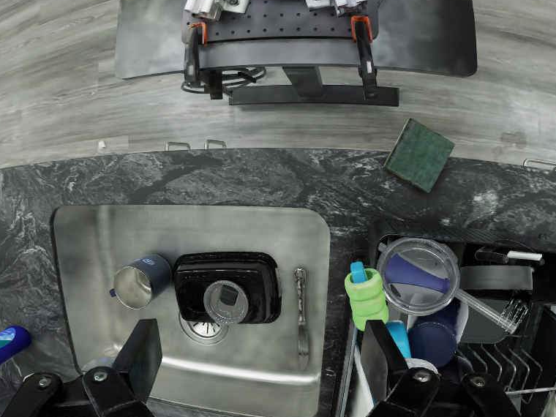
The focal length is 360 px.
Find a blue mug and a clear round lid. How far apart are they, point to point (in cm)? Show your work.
Blue mug: at (143, 279), depth ≈ 76.1 cm
Clear round lid: at (227, 306), depth ≈ 68.7 cm
Offset across the image ≈ 19.7 cm
Depth offset = 76.1 - 68.7 = 7.4 cm
Total distance = √(offset across the image² + depth offset²) = √(19.7² + 7.4²) = 21.0 cm
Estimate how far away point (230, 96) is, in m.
0.70
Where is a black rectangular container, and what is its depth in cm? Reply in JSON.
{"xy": [196, 281], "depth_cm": 69.4}
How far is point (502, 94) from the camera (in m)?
1.10
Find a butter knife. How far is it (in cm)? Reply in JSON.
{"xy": [298, 273], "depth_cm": 68.7}
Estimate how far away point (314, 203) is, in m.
0.52
